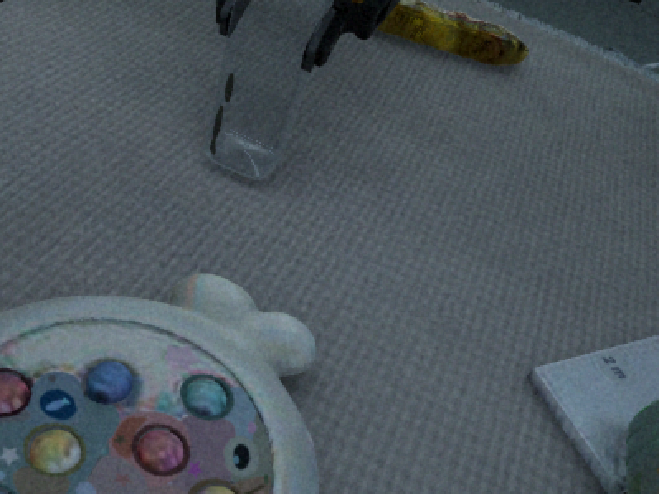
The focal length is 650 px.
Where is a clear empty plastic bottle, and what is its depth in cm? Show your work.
Position in the image: (268, 76)
Edges: (229, 20), (307, 45)
Apparent span = sqrt((307 - 229)^2 + (45 - 20)^2) = 82 px
Real span ≈ 5.2 cm
Depth = focal length * real span / apparent span = 650 * 5.2 / 82 = 41.2 cm
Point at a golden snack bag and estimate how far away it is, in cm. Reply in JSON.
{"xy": [491, 50], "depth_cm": 74.8}
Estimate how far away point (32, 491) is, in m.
0.258
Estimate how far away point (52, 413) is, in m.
0.282
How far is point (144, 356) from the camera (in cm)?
31.3
